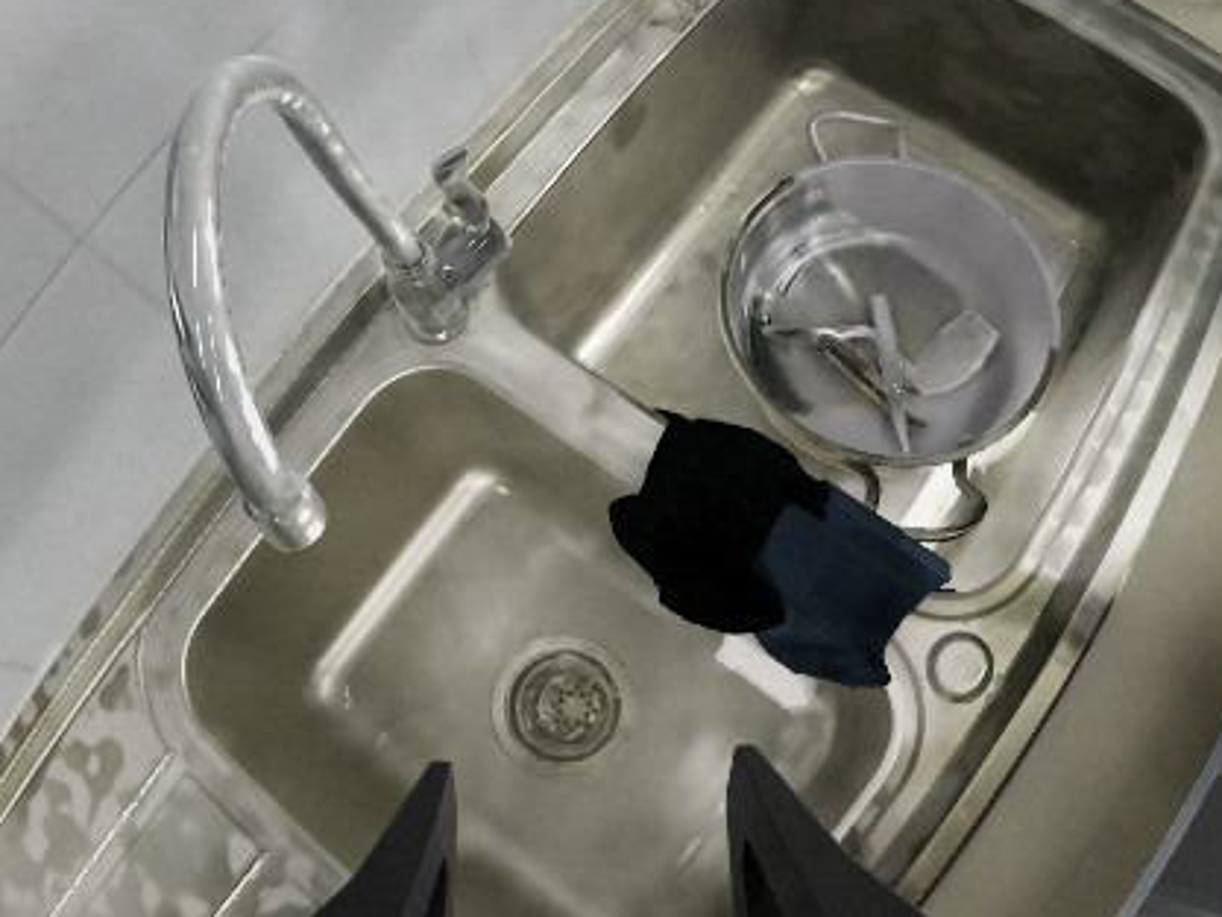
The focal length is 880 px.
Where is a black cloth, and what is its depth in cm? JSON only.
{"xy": [698, 473], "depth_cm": 47.6}
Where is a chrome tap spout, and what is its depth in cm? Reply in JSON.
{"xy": [197, 326], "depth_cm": 24.2}
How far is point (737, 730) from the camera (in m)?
0.61
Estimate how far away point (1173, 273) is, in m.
0.49
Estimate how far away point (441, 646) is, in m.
0.67
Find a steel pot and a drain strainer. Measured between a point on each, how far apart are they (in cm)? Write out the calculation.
Steel pot: pixel (798, 279), depth: about 73.4 cm
Drain strainer: pixel (575, 719), depth: about 69.4 cm
Offset in the image plane: about 41.3 cm
Depth offset = 73.4 - 69.4 = 4.0 cm
Distance = sqrt(offset in the image plane^2 + depth offset^2) = sqrt(41.3^2 + 4.0^2) = 41.5 cm
